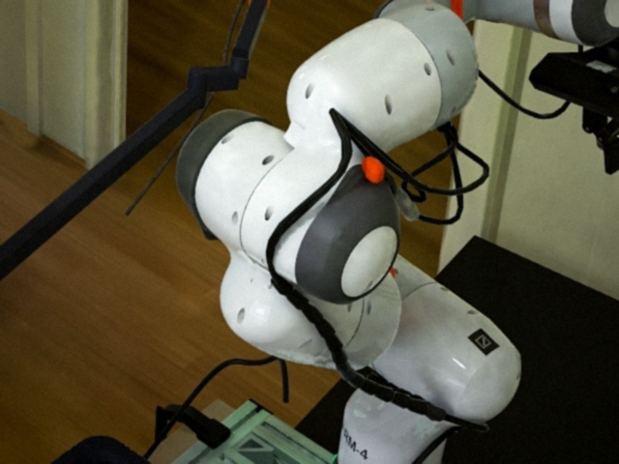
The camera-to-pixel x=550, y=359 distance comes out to 2.9 m.
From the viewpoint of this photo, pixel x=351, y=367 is 1.8 m away.
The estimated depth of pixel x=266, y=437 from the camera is 2.3 m.
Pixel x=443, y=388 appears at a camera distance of 1.9 m.
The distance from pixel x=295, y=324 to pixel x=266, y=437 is 0.6 m.
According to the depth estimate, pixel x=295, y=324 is 1.7 m from the camera.
